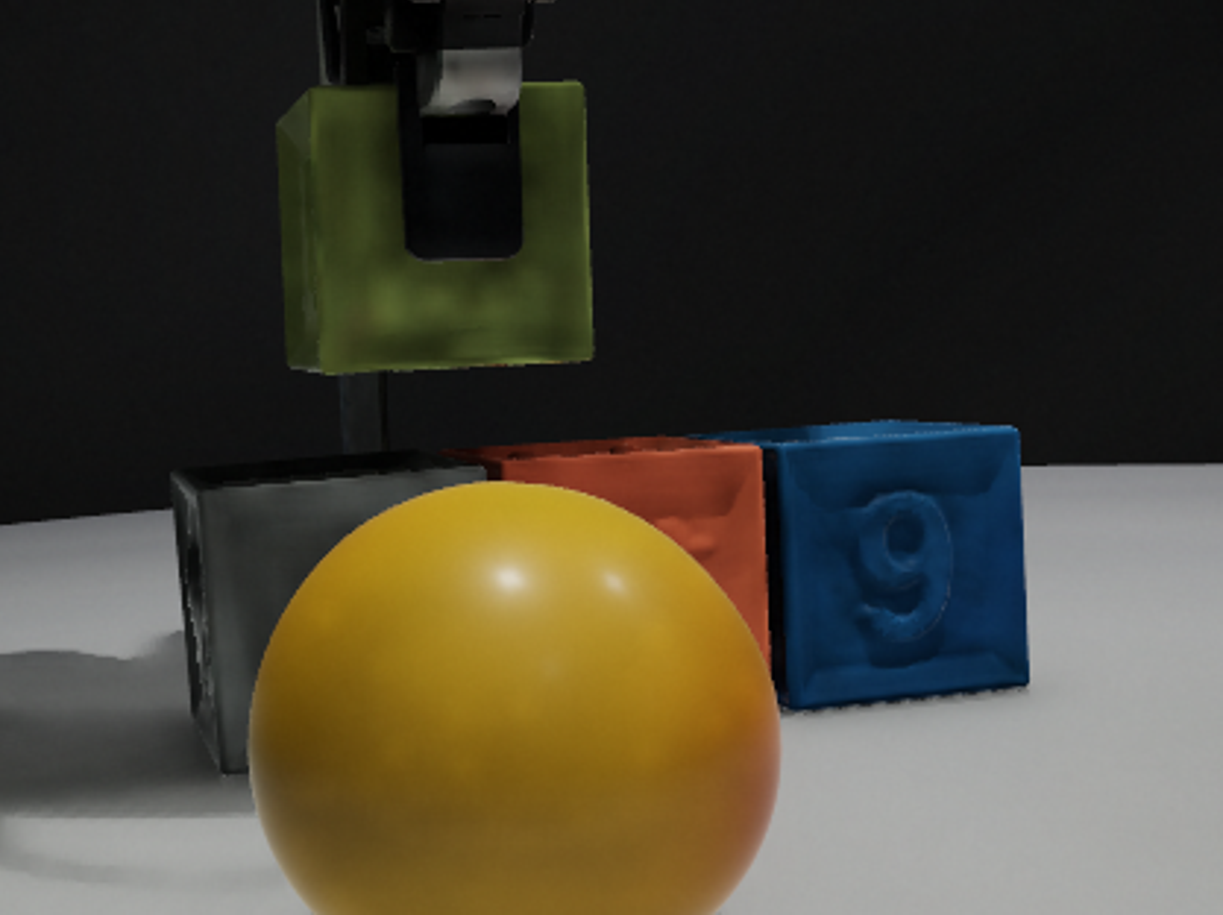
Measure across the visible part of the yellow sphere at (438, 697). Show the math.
True size ≈ 5.9 cm
Opposite edges: (252, 697), (776, 697)
Size in the image = 776 - 252 = 524 px
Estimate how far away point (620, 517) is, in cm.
19.9
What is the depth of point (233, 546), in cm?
31.2
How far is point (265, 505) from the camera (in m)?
0.312
